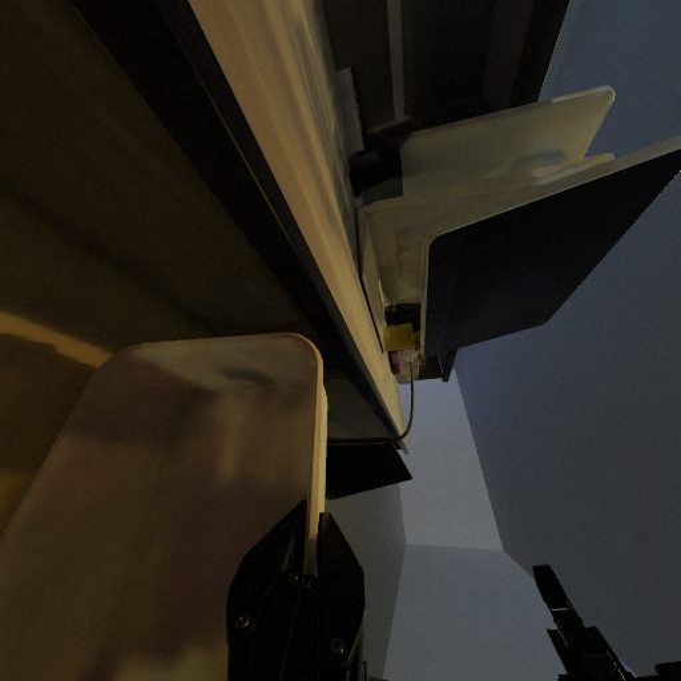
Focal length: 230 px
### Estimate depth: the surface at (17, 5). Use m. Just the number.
0.088

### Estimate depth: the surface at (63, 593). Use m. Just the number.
0.127

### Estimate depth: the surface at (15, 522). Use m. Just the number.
0.114

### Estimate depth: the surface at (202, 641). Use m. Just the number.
0.135

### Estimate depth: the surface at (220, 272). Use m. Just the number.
0.207

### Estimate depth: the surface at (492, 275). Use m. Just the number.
0.348

